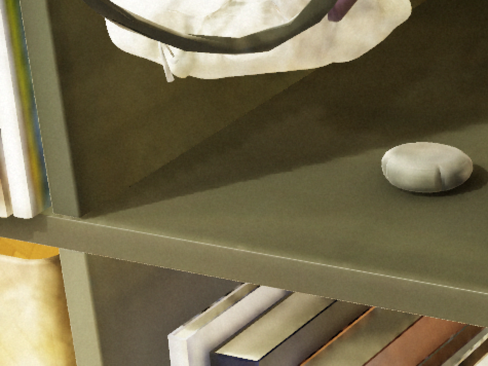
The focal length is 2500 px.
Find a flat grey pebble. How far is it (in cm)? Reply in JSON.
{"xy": [433, 169], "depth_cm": 106.9}
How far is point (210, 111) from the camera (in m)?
1.164
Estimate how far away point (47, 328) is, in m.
1.132
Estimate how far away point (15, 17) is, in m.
1.076
